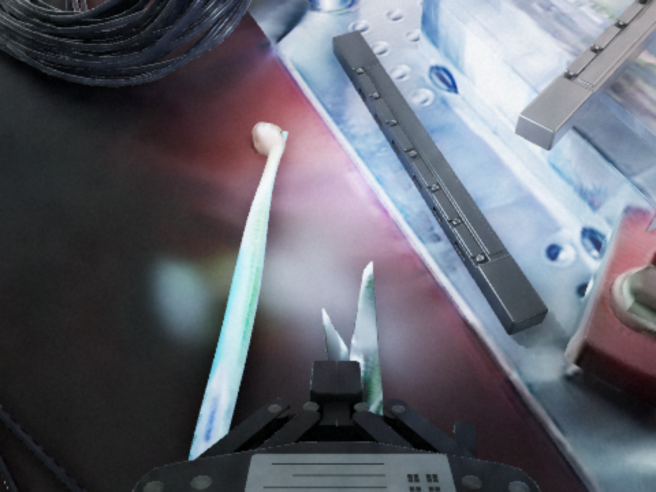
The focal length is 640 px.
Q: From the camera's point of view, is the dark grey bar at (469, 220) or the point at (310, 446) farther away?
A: The dark grey bar at (469, 220) is deeper.
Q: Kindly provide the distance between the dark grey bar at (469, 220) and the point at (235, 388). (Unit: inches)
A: Somewhere around 5.3 inches.
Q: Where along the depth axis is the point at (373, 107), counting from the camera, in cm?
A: 35.9 centimeters from the camera.
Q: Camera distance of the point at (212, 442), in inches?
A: It's roughly 9.6 inches from the lens.
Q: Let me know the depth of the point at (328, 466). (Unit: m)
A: 0.148 meters, roughly.
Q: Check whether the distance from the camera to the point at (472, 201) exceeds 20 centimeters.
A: Yes
